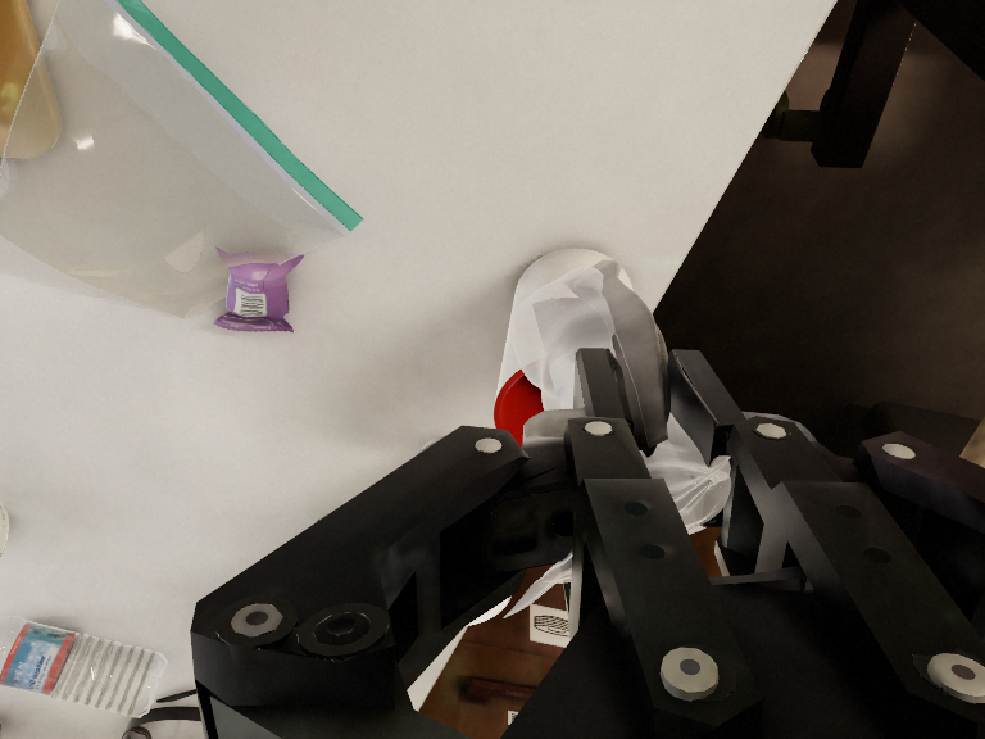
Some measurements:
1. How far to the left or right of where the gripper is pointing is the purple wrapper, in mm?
178 mm to the left
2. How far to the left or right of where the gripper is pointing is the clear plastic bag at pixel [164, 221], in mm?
211 mm to the left
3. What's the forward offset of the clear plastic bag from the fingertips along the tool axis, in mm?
Roughly 264 mm
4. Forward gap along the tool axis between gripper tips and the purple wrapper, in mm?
Roughly 303 mm
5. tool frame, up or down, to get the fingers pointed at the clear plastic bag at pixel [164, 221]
Down
